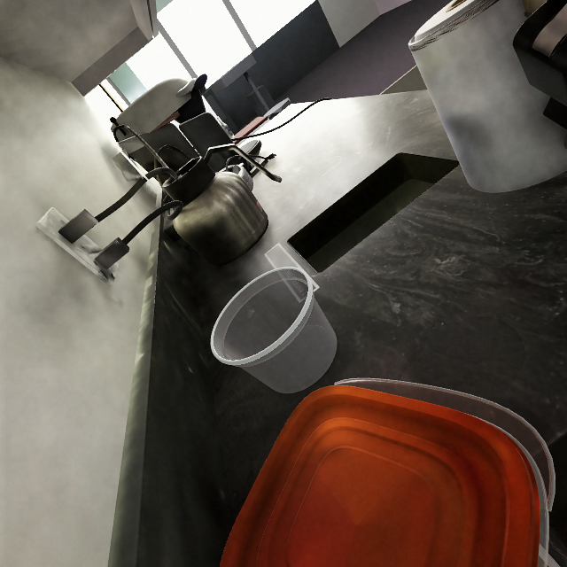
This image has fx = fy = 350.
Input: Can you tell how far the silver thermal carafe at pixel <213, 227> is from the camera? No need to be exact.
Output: 60 centimetres.
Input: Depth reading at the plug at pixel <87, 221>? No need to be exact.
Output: 39 centimetres.
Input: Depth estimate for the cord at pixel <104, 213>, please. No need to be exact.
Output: 41 centimetres.
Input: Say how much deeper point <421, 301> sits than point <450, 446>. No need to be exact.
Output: 14 centimetres.
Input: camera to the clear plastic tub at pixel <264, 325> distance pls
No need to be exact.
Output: 40 centimetres.
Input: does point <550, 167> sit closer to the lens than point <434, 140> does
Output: Yep.
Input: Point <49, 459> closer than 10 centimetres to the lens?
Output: Nope.
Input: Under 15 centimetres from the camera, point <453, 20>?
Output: Nope.
